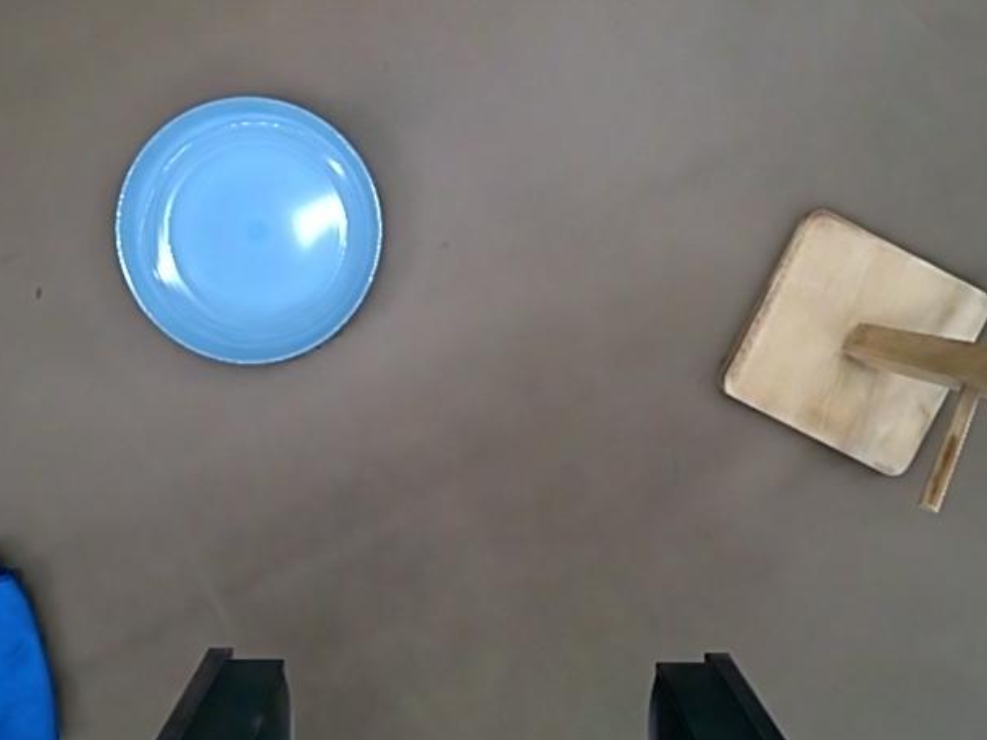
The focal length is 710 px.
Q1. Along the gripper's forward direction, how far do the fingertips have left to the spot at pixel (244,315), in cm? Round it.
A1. 41 centimetres

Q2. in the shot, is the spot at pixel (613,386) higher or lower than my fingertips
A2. higher

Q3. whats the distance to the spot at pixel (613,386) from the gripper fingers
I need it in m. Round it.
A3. 0.44 metres

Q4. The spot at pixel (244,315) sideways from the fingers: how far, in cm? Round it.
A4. 17 centimetres left

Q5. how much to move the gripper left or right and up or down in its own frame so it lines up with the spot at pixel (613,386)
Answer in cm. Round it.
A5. 12 centimetres right / 2 centimetres down

